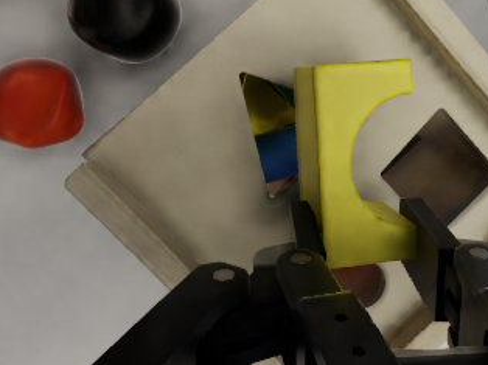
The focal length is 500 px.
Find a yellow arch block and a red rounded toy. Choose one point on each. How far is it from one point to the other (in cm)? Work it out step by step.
Yellow arch block: pixel (322, 174), depth ≈ 14.3 cm
Red rounded toy: pixel (36, 118), depth ≈ 25.9 cm
Gap in the image plane ≈ 13.8 cm
Depth gap = 25.9 − 14.3 = 11.6 cm
Total distance = √(gap in the image plane² + depth gap²) = √(13.8² + 11.6²) = 18.0 cm
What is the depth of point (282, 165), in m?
0.28
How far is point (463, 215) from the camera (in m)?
0.19
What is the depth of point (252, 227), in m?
0.19
